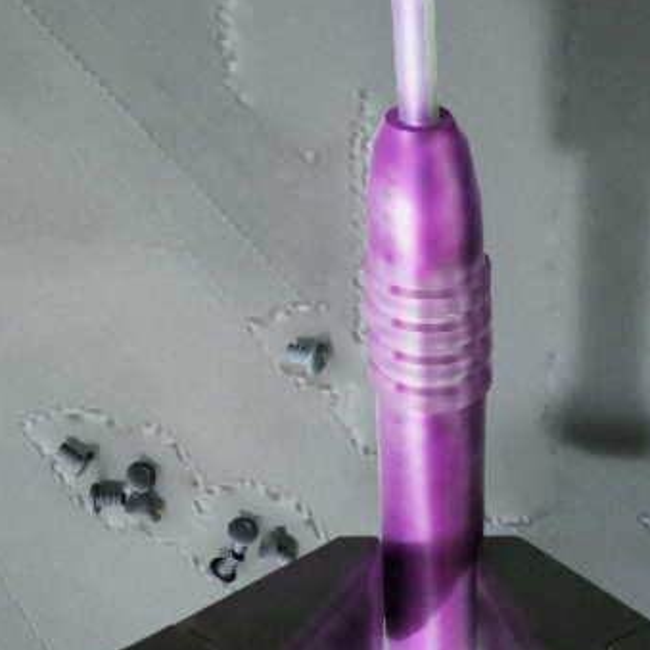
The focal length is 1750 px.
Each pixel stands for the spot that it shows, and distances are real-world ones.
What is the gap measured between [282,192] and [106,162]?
0.075 feet

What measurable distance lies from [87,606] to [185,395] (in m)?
0.052

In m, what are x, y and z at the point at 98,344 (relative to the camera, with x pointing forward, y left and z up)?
(0.238, 0.030, -0.002)

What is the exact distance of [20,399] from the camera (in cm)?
25.0

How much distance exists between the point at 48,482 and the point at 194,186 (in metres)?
0.063

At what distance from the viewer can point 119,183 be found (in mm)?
219

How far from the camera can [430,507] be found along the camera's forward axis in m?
0.152

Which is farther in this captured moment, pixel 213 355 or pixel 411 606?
pixel 213 355

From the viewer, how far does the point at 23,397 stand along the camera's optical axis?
9.81 inches

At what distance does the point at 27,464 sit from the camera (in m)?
0.258

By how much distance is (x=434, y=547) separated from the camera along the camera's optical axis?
15.5 cm

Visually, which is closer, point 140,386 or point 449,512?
point 449,512

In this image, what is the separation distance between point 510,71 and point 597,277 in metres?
0.029

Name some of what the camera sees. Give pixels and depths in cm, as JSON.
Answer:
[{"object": "purple precision screwdriver", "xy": [430, 585], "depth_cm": 15.8}]

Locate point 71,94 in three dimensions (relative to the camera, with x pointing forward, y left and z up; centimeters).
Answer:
(21.2, 3.0, 2.8)

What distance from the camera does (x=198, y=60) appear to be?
0.203m

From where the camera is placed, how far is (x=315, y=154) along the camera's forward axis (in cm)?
20.6

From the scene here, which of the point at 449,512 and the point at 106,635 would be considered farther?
the point at 106,635
